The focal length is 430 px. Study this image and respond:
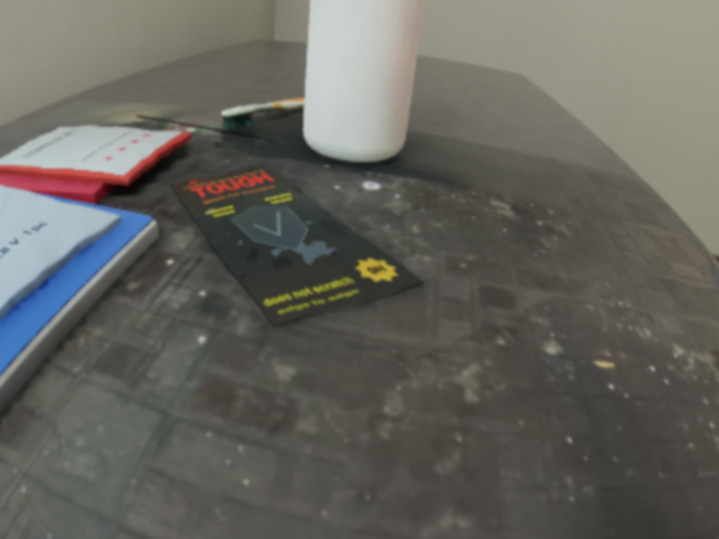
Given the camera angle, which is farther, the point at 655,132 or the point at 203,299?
the point at 655,132

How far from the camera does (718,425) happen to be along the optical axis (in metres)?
0.127

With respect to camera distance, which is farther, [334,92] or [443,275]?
[334,92]

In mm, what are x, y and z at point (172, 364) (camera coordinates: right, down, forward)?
(-63, 33, 134)

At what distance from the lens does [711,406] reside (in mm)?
136

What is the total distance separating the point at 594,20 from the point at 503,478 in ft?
4.228

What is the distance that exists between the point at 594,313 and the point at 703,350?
6.6cm

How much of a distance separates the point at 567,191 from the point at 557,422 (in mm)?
225

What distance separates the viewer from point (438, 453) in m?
0.120

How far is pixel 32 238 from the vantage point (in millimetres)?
150

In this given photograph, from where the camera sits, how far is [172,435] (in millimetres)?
112

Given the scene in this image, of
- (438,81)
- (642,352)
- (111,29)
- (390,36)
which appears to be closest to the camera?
(642,352)

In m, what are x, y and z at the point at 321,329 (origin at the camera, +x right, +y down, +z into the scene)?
(-0.014, 0.022, 0.158)

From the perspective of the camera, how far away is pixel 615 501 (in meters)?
0.105

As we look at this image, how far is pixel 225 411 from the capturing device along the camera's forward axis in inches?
4.84

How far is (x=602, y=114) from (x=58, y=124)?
1.321 m

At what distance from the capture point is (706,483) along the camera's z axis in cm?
10.6
